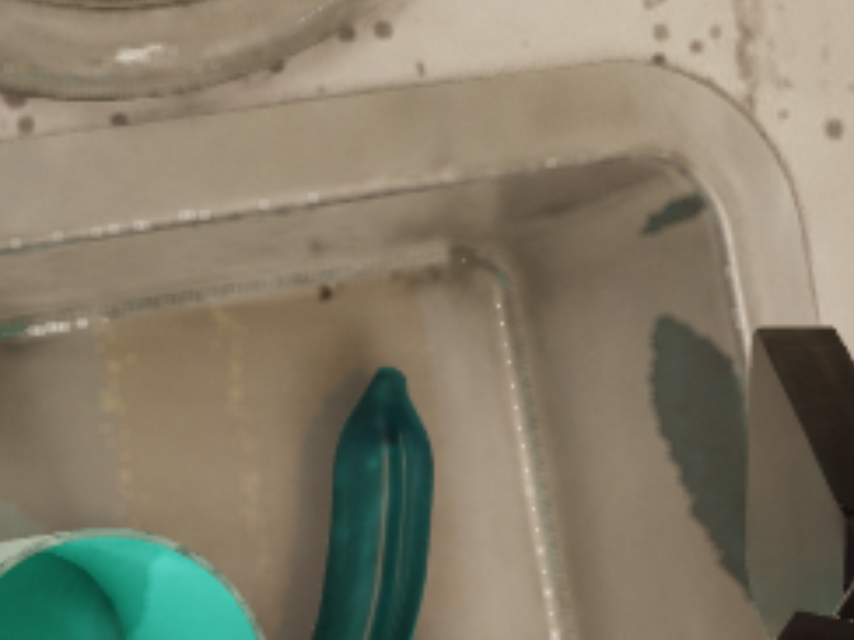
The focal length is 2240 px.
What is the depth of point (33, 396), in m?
0.37
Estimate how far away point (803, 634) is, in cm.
10.9
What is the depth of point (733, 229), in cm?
34.1
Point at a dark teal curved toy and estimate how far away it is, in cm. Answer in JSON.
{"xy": [372, 501], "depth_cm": 36.7}
